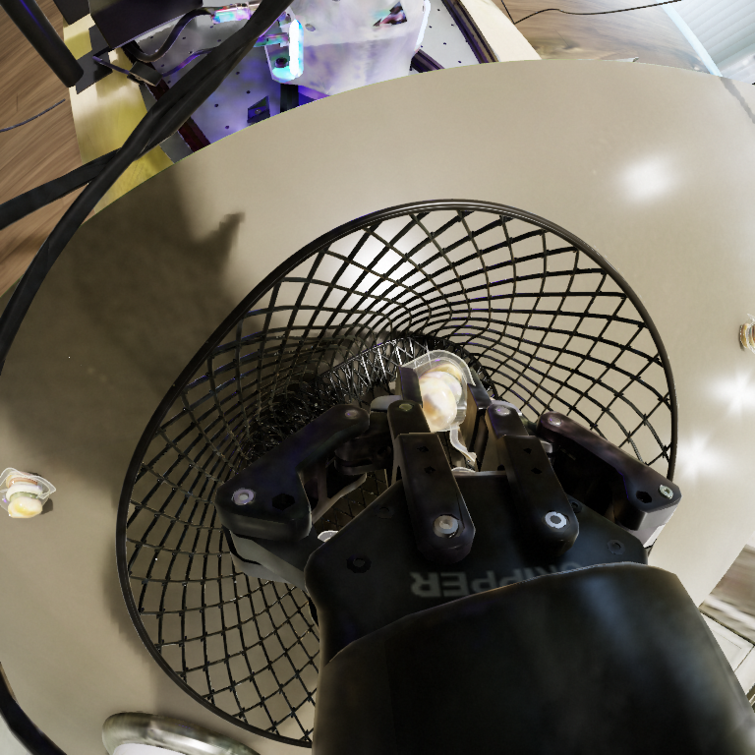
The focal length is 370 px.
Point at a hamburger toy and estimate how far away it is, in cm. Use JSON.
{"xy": [449, 412], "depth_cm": 14.5}
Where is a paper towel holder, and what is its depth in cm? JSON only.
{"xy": [179, 741], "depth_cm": 16.3}
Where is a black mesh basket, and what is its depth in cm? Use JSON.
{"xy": [432, 204], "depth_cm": 8.4}
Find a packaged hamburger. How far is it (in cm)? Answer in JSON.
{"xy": [29, 491], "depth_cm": 13.9}
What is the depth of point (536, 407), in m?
0.214
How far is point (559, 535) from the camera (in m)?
0.068
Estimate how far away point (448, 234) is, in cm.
19.8
